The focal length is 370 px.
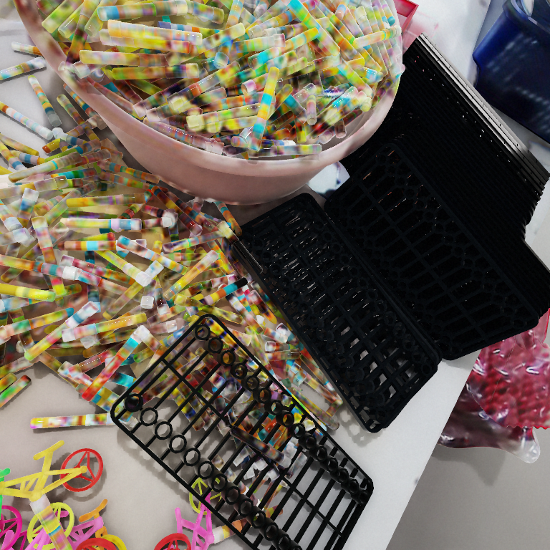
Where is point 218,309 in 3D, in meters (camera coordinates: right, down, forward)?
(-0.049, 0.029, 0.321)

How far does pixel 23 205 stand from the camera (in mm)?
281

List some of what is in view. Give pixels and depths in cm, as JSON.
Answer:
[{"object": "toy bicycle", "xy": [51, 525], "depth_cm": 24.5}, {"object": "single candy stick", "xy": [205, 262], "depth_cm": 32.9}, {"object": "black tray", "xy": [503, 277], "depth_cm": 35.4}]

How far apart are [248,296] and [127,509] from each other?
19.5cm

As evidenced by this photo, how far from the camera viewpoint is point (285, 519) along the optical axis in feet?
1.048

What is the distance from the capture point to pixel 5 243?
273 mm

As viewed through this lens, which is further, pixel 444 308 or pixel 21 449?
pixel 444 308

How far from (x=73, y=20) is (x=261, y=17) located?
5.18 inches

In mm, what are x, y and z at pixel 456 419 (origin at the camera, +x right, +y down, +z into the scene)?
(419, 333, 863)

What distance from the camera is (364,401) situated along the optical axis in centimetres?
33.7

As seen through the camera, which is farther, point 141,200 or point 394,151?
point 394,151

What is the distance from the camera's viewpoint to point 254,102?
0.280 metres

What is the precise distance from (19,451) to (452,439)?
90.6 cm

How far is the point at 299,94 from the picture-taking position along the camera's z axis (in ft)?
0.989

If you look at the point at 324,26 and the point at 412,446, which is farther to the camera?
the point at 412,446

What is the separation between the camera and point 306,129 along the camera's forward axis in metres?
0.310

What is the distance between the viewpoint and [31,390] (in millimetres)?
295

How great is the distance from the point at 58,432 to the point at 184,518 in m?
0.120
